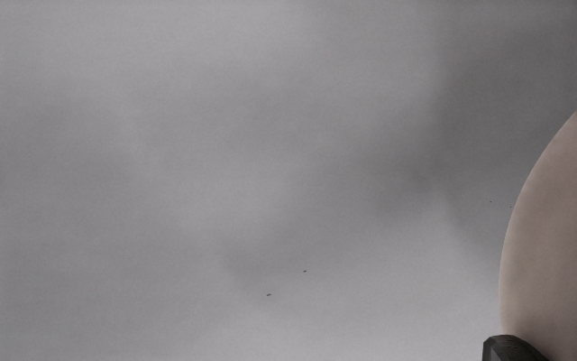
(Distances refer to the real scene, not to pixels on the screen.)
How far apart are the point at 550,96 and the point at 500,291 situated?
71 mm

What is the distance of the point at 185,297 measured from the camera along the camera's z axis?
0.20 m

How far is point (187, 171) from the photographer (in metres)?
0.16

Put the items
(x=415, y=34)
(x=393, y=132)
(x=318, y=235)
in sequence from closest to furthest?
1. (x=415, y=34)
2. (x=393, y=132)
3. (x=318, y=235)

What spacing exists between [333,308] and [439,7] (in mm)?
128

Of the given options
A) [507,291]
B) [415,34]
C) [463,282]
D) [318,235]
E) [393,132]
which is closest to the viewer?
[507,291]

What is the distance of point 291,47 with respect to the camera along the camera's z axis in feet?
0.46

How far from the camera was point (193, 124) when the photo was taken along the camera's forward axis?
149 mm

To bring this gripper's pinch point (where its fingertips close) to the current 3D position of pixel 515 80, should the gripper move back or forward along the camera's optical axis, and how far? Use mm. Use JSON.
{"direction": "forward", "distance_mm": 45}

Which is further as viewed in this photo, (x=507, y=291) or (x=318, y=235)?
(x=318, y=235)

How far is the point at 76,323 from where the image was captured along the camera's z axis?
7.81 inches

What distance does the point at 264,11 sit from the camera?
13.1cm

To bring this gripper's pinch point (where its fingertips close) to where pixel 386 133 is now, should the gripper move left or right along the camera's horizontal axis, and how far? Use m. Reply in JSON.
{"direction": "left", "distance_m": 0.020}

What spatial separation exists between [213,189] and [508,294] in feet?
0.28

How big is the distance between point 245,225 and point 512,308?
0.09 metres

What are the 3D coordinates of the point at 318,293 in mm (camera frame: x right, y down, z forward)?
(12, 43, 218)

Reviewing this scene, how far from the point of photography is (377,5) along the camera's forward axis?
0.448 ft

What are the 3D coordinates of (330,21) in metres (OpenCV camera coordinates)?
(0.010, -0.038, 0.137)

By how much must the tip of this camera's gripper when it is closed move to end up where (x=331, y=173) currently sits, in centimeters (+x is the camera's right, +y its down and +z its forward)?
(-3.5, -4.1, 5.6)

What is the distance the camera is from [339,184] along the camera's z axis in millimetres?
177

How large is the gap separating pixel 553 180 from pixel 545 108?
0.07m

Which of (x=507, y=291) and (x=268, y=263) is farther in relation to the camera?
(x=268, y=263)

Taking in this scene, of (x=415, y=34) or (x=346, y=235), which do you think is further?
(x=346, y=235)

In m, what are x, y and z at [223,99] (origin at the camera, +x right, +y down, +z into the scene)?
(-0.017, -0.021, 0.146)

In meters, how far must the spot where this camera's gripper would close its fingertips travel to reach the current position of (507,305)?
0.01

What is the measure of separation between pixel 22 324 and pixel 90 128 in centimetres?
8.8

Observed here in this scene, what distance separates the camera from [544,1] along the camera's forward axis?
14.6 cm
